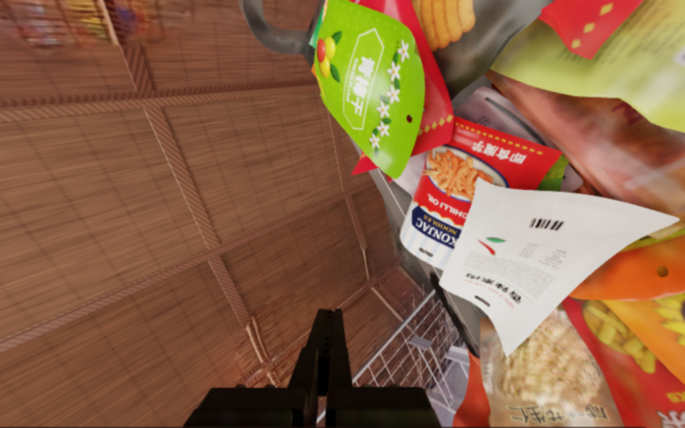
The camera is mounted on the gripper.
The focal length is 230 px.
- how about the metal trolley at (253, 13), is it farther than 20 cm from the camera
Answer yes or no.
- yes
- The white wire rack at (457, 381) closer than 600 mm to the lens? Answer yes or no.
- no
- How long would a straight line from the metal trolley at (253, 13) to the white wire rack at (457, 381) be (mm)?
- 1308 mm
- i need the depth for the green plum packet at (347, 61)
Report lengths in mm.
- 250 mm
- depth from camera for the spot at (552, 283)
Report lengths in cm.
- 25.2 cm
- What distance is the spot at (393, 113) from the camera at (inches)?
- 9.5 in
